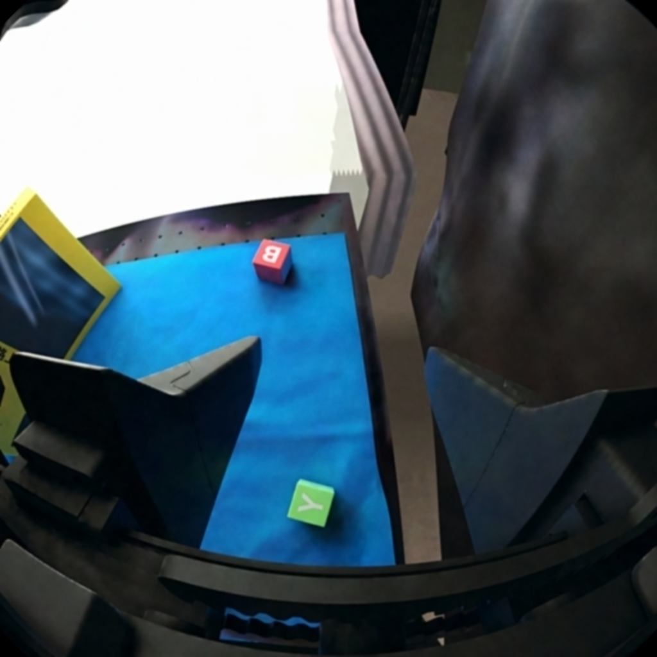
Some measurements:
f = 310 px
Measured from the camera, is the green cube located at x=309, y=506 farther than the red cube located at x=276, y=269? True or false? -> False.
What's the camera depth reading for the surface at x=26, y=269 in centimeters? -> 18.0 centimetres.
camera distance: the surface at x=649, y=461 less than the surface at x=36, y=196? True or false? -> True.
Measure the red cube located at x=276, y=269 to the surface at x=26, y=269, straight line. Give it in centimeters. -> 25.1 centimetres.
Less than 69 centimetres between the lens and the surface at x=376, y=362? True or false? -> True.
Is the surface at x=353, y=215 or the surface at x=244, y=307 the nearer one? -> The surface at x=244, y=307.
